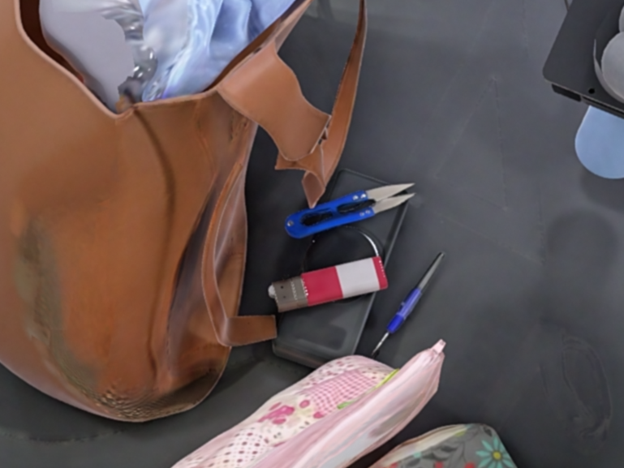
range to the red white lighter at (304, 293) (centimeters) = 116.3
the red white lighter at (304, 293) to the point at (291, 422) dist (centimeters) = 10.3
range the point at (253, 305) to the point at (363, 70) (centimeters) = 20.4
